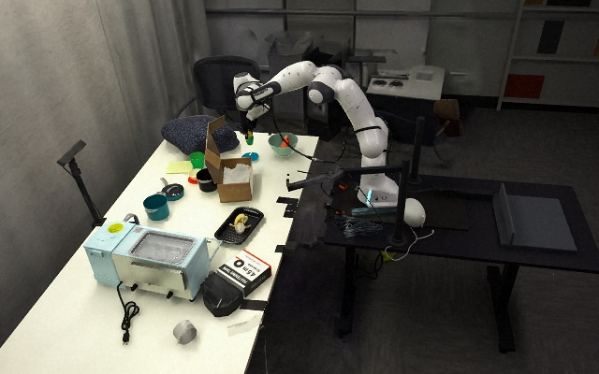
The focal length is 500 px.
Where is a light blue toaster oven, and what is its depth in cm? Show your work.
Pixel: (157, 270)
Endpoints: (111, 286), (219, 240)
Span in the image = √((219 − 111)² + (286 − 240)²) = 117 px
Actual span ≈ 47.3 cm
Distance = focal length × actual span ÷ span in the image = 500 × 47.3 ÷ 117 = 202.1 cm
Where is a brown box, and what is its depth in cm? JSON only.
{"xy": [234, 190], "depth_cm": 244.5}
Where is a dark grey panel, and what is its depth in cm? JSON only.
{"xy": [514, 212], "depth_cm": 239.0}
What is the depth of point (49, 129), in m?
2.367
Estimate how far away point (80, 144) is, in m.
2.212
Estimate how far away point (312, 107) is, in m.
4.289
